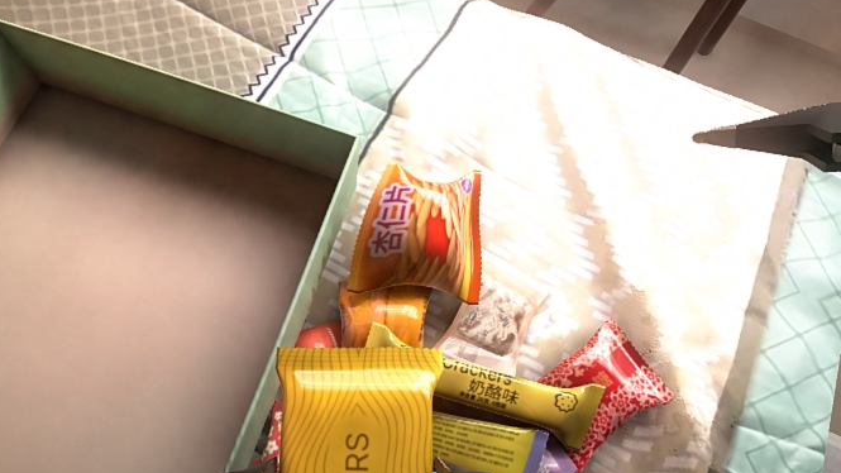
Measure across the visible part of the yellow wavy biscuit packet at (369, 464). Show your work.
Actual span ≈ 5.4 cm
Edges: (279, 464), (432, 464)
Apparent span = 432 − 279 = 153 px
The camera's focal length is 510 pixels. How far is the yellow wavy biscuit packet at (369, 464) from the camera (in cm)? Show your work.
Depth = focal length × actual span / apparent span = 510 × 5.4 / 153 = 18.0 cm
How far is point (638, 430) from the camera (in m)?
0.28
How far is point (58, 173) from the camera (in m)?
0.31
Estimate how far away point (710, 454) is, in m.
0.28
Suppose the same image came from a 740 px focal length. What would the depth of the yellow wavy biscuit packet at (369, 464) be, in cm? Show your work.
Depth = focal length × actual span / apparent span = 740 × 5.4 / 153 = 26.1 cm
